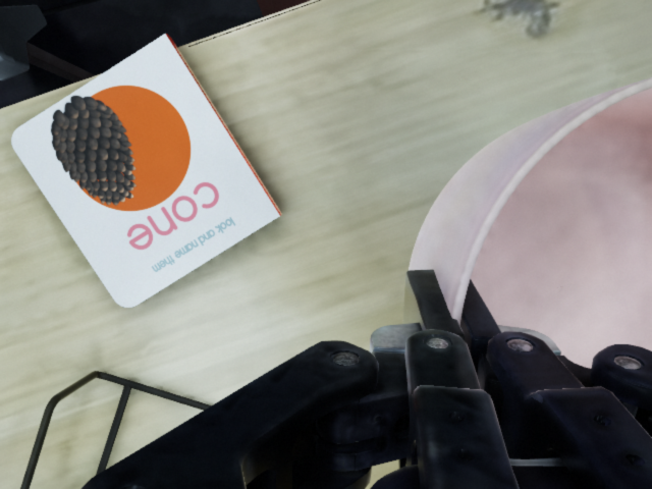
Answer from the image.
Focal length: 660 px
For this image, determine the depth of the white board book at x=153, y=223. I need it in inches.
It's 12.4 in away.
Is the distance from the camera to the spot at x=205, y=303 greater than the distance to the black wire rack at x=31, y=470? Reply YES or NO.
YES
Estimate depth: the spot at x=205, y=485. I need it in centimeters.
Approximately 8.8 cm.
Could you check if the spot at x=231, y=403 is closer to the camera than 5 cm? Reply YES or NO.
NO
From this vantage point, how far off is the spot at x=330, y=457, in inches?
Maybe 4.8 in.
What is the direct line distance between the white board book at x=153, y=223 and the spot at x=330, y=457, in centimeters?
approx 21.4 cm
